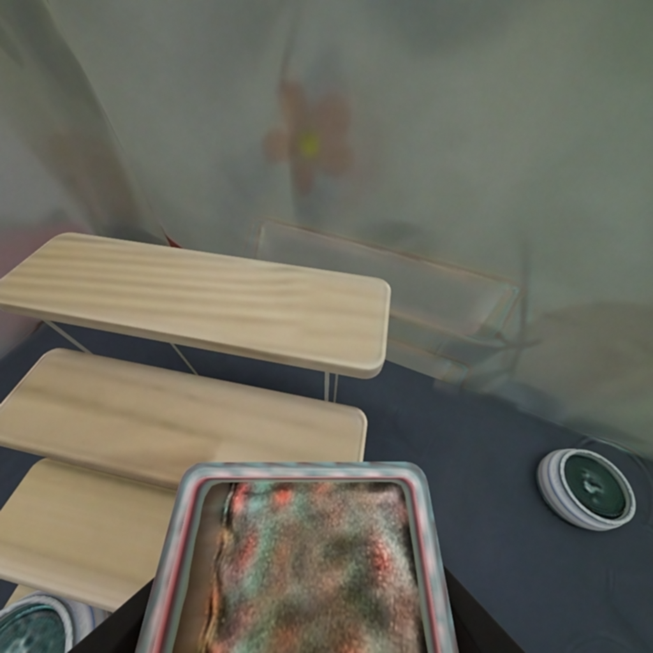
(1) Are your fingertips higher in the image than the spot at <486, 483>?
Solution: no
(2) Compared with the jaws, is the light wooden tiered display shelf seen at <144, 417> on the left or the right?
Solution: left
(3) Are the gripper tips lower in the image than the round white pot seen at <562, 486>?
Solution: yes
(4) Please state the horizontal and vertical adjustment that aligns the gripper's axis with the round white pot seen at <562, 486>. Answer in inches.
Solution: 8.2 inches to the right, 4.0 inches down
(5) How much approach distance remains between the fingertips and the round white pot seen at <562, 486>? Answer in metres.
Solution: 0.155 metres
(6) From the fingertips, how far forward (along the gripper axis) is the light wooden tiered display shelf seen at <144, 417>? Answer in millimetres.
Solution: 77 millimetres
